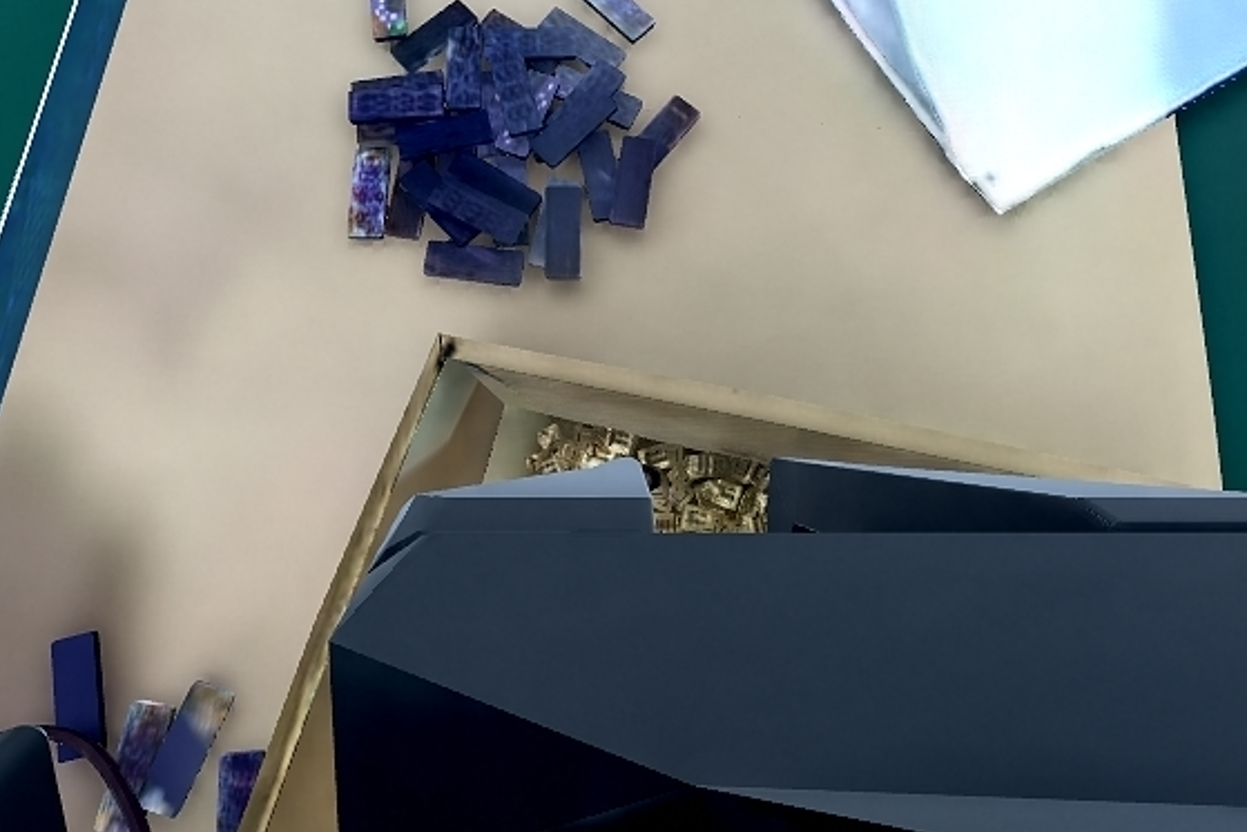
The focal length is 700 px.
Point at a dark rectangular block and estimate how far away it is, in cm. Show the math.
Location: (563, 244)
Edges: (563, 185), (563, 281)
Apparent size = 281 - 185 = 96 px
Actual size ≈ 2.9 cm
Distance from the camera = focal length · actual size / apparent size = 700 · 2.9 / 96 = 21.1 cm
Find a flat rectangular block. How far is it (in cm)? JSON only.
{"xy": [190, 752], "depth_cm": 16.5}
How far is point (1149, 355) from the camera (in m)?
0.194
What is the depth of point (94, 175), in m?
0.204
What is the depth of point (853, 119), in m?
0.213
